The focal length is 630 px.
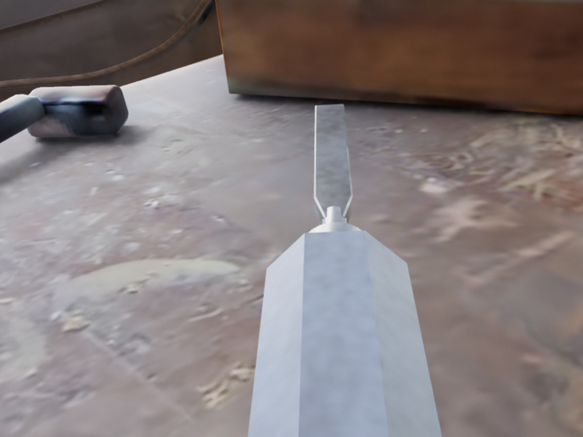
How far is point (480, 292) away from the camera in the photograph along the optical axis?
233 millimetres

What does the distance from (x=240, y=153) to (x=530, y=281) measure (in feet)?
0.59

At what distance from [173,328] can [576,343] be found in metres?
0.14

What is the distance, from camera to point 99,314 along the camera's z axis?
0.24 metres

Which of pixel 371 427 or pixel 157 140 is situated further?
pixel 157 140

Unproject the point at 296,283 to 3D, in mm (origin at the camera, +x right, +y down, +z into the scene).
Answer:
(1, 12, 116)

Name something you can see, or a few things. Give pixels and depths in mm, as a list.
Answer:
- chisel (363,358): 97 mm
- hammer (50,120): 389 mm

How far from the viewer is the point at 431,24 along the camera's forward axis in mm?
358

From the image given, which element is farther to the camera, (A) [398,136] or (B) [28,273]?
(A) [398,136]

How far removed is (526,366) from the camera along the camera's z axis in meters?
0.20

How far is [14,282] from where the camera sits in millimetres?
266

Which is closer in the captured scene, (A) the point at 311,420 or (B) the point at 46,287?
(A) the point at 311,420

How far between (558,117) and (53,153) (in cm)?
29.6

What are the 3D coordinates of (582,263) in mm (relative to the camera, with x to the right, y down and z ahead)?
(111, 17, 243)

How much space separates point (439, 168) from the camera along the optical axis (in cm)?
32.0

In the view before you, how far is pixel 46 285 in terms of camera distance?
0.26 meters

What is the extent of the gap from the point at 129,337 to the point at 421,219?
0.437 feet

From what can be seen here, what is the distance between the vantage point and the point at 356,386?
0.303 feet
